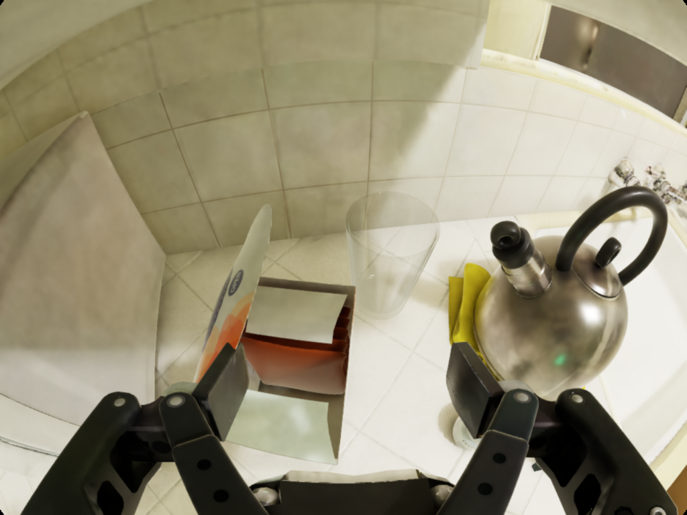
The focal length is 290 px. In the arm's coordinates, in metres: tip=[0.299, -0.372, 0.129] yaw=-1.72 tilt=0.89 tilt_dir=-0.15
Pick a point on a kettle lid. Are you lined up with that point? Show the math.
Kettle lid: pixel (606, 285)
Going straight down, the gripper lands at: (345, 384)
Error right in the image ≈ 0.249 m
Error up in the image ≈ 0.056 m
Image right, in the arm's axes = (cos(yaw), sin(yaw)) = (cos(-1.72), sin(-1.72)) = (-0.149, -0.989)
Image up, in the arm's axes = (-sin(yaw), cos(yaw)) = (0.989, -0.149)
Move = error right × image right + error up × image up = 0.249 × (-0.149, -0.989) + 0.056 × (0.989, -0.149) = (0.018, -0.255) m
Goal = tip + move = (0.299, -0.372) + (0.018, -0.255) = (0.317, -0.627) m
Distance to move = √(0.018² + (-0.255)²) = 0.256 m
Lined up (within 0.02 m)? 0.256 ≥ 0.02, so no
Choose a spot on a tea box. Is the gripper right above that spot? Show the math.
Tea box: pixel (291, 315)
Going straight down, the gripper lands at: (345, 384)
Error right in the image ≈ -0.041 m
Error up in the image ≈ 0.056 m
Image right, in the arm's axes = (cos(yaw), sin(yaw)) = (cos(-1.72), sin(-1.72)) = (-0.149, -0.989)
Image up, in the arm's axes = (-sin(yaw), cos(yaw)) = (0.989, -0.149)
Move = error right × image right + error up × image up = -0.041 × (-0.149, -0.989) + 0.056 × (0.989, -0.149) = (0.061, 0.032) m
Goal = tip + move = (0.299, -0.372) + (0.061, 0.032) = (0.360, -0.340) m
Distance to move = √(0.061² + 0.032²) = 0.069 m
Lined up (within 0.02 m)? 0.069 ≥ 0.02, so no
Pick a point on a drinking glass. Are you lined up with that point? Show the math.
Drinking glass: pixel (392, 269)
Going straight down, the gripper lands at: (345, 384)
Error right in the image ≈ 0.041 m
Error up in the image ≈ 0.099 m
Image right, in the arm's axes = (cos(yaw), sin(yaw)) = (cos(-1.72), sin(-1.72)) = (-0.149, -0.989)
Image up, in the arm's axes = (-sin(yaw), cos(yaw)) = (0.989, -0.149)
Move = error right × image right + error up × image up = 0.041 × (-0.149, -0.989) + 0.099 × (0.989, -0.149) = (0.092, -0.055) m
Goal = tip + move = (0.299, -0.372) + (0.092, -0.055) = (0.391, -0.427) m
Distance to move = √(0.092² + (-0.055)²) = 0.107 m
Lined up (within 0.02 m)? 0.107 ≥ 0.02, so no
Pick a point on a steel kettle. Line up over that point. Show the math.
Steel kettle: pixel (534, 345)
Going straight down, the gripper lands at: (345, 384)
Error right in the image ≈ 0.177 m
Error up in the image ≈ 0.029 m
Image right, in the arm's axes = (cos(yaw), sin(yaw)) = (cos(-1.72), sin(-1.72)) = (-0.149, -0.989)
Image up, in the arm's axes = (-sin(yaw), cos(yaw)) = (0.989, -0.149)
Move = error right × image right + error up × image up = 0.177 × (-0.149, -0.989) + 0.029 × (0.989, -0.149) = (0.002, -0.179) m
Goal = tip + move = (0.299, -0.372) + (0.002, -0.179) = (0.301, -0.551) m
Distance to move = √(0.002² + (-0.179)²) = 0.179 m
Lined up to begin with (within 0.02 m)? 0.179 ≥ 0.02, so no
